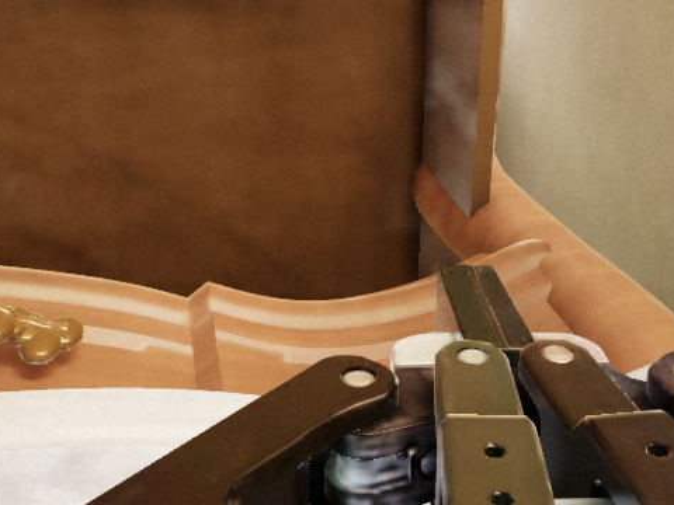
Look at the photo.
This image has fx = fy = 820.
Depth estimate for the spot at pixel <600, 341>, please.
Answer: The spot at pixel <600, 341> lies at roughly 25.4 cm from the camera.
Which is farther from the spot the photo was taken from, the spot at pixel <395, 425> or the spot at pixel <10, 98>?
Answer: In this photo, of the spot at pixel <395, 425> and the spot at pixel <10, 98>, the more distant one is the spot at pixel <10, 98>.
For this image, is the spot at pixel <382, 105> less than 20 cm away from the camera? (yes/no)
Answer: No.
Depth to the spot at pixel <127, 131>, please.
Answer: The range from the camera to the spot at pixel <127, 131> is 37.7 cm.
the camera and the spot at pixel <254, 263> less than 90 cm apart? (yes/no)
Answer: Yes.
